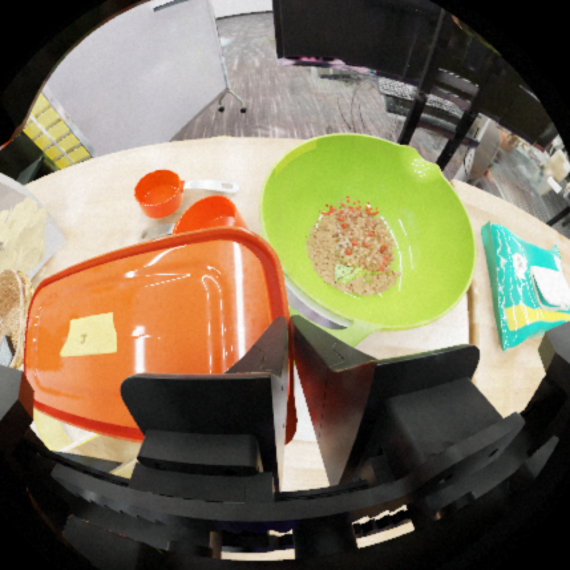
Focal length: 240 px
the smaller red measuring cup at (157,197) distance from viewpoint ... 0.275 m
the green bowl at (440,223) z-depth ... 0.205 m
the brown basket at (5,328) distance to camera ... 0.194 m
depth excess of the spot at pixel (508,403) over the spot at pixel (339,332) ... 0.049 m
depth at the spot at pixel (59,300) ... 0.124 m
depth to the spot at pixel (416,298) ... 0.204 m
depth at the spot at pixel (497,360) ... 0.208 m
